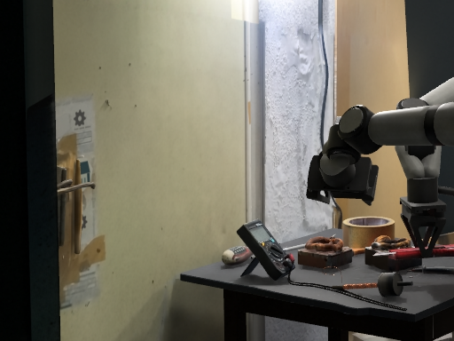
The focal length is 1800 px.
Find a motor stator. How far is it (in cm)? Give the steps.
Pixel: (326, 247)
Edges: (297, 252), (352, 252)
Size in pixels = 352 - 297 = 55 px
Physical size: about 10.5 cm
Distance from the camera = focal length * physical size / size in pixels = 1800 * 10.5 / 55 = 343.6 cm
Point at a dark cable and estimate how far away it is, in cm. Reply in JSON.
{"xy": [324, 96], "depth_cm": 377.1}
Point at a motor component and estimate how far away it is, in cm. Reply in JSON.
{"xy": [390, 283], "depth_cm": 321.8}
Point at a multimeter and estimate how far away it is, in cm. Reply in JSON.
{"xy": [265, 248], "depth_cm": 336.9}
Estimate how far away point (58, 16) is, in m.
3.129
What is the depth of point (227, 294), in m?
3.468
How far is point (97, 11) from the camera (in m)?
3.209
